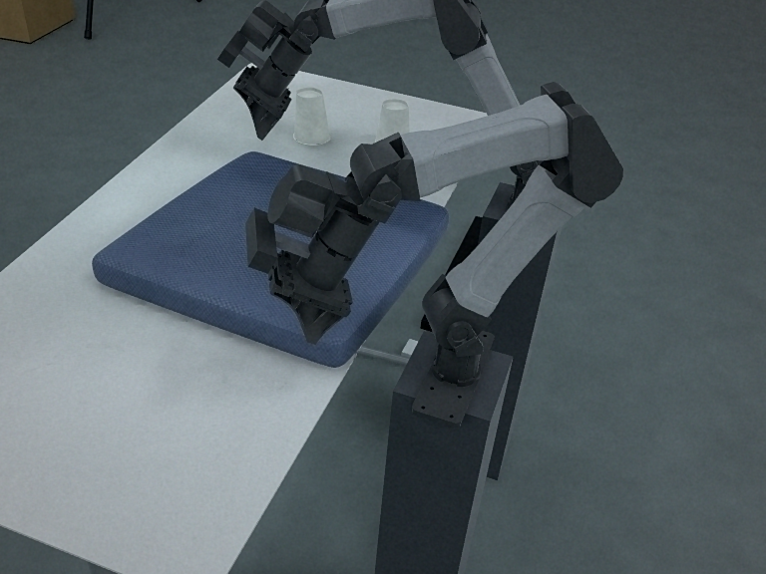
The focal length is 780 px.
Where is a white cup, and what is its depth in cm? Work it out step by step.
Location: (303, 134)
Edge pixels: (312, 86), (312, 145)
Span in pixels = 145 - 86 = 59 px
Real span ≈ 11.8 cm
Depth = focal length * real span / span in pixels = 780 * 11.8 / 59 = 156.0 cm
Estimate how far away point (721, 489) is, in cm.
188.8
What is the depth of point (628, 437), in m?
2.002
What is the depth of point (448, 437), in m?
1.102
